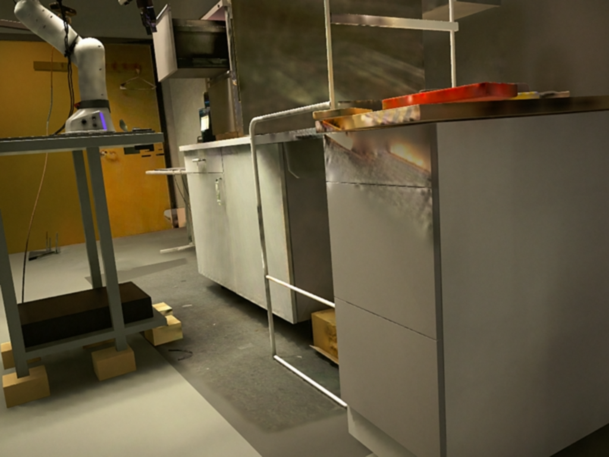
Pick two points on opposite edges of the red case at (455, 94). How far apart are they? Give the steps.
True size: about 26.3 cm
Edge pixels: (383, 100), (517, 89)
Size in the image = sqrt((517 - 383)^2 + (100 - 89)^2) = 134 px
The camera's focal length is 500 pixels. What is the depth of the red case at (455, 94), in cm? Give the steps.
Distance from the camera = focal length * true size / size in the image = 500 * 26.3 / 134 = 98.1 cm
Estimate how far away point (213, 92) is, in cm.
276.5
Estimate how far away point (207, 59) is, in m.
2.476
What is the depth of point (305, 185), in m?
2.028
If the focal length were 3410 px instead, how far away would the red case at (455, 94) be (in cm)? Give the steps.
Distance from the camera = focal length * true size / size in the image = 3410 * 26.3 / 134 = 669.3 cm
